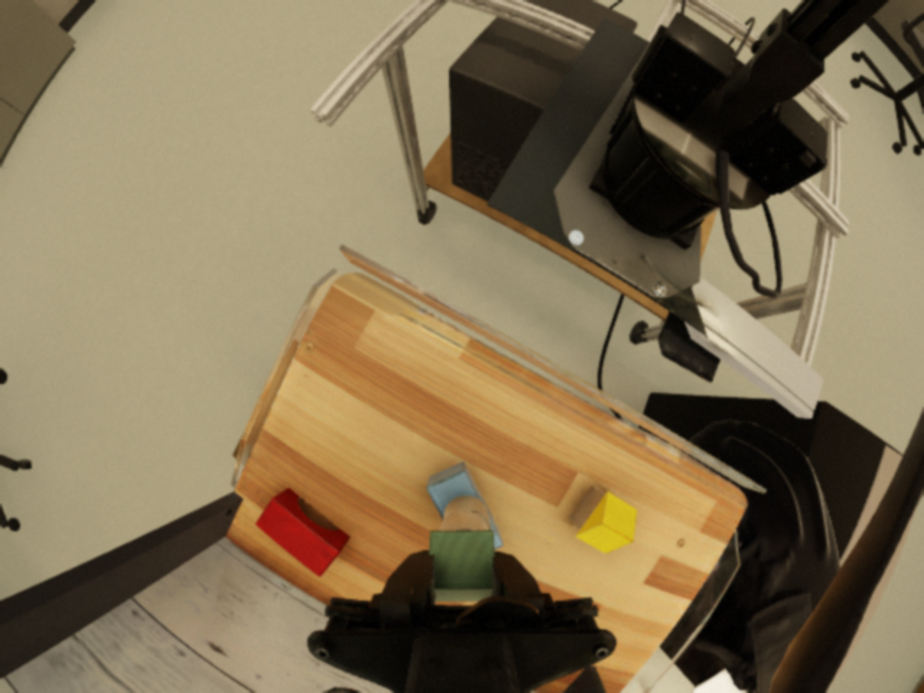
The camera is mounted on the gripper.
(1) how far do I still have to push forward to be even with the blue block at pixel (446, 478)
A rough figure will do.
Solution: 3 in
(2) Looking at this frame, should the TCP go left to align with the red arch block at pixel (319, 540)? True or false?
Solution: true
(3) Please estimate the fingertips' distance from the yellow roof block at pixel (618, 533). A rough figure will do.
Solution: 5 in
(4) In end-effector terms, how much left/right and up/down until the tool tip points at the blue block at pixel (446, 478)? A rough figure will do.
Solution: left: 0 in, up: 1 in
